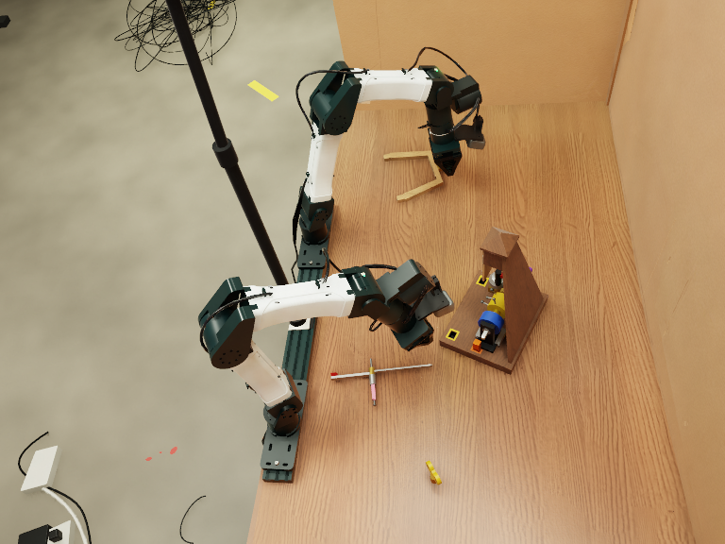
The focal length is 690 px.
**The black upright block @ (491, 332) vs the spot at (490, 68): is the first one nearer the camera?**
Yes

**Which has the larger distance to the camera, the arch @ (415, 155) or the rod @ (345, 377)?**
For the arch @ (415, 155) versus the rod @ (345, 377), the deeper object is the arch.

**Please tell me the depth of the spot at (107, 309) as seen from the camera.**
The spot at (107, 309) is at a depth of 2.7 m.

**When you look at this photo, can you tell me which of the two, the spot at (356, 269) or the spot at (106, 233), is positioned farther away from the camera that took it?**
For the spot at (356, 269) versus the spot at (106, 233), the deeper object is the spot at (106, 233).

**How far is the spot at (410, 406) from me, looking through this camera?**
The distance from the camera to the spot at (410, 406) comes out to 1.5 m.

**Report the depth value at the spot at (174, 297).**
From the lens, the spot at (174, 297) is about 2.7 m away.

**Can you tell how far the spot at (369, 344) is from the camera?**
The distance from the camera to the spot at (369, 344) is 1.6 m.

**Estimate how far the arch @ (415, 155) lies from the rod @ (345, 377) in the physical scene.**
The vector from the rod @ (345, 377) to the arch @ (415, 155) has a length of 0.7 m.

